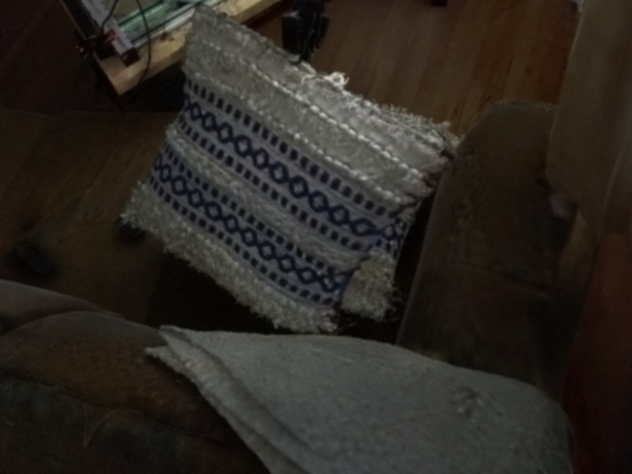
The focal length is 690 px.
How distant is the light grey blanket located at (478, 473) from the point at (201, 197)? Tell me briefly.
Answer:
About 2.2 feet, straight-line.
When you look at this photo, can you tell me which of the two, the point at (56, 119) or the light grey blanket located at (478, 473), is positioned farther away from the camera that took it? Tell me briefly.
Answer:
The point at (56, 119), I'd say.
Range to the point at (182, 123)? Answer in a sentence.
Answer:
That's 4.1 feet.
